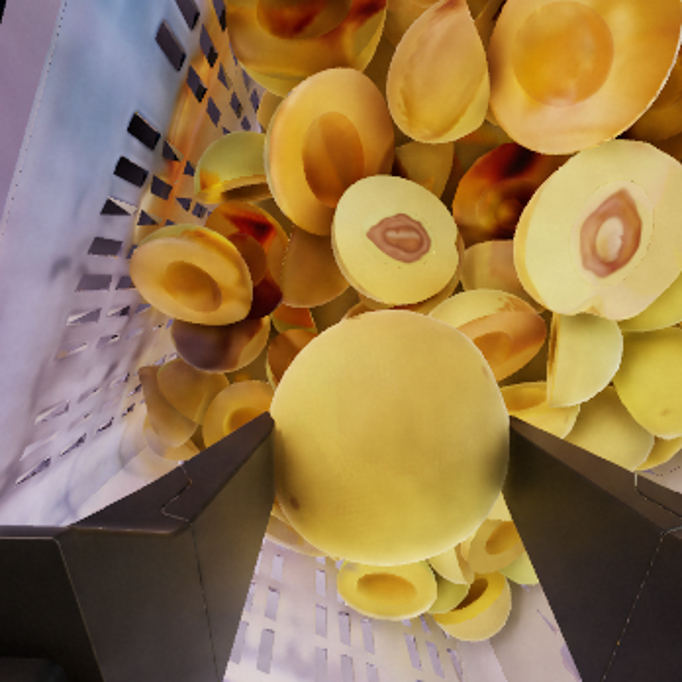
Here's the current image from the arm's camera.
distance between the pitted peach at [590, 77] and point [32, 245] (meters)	0.206
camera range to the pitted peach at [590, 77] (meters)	0.168
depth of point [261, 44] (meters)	0.206
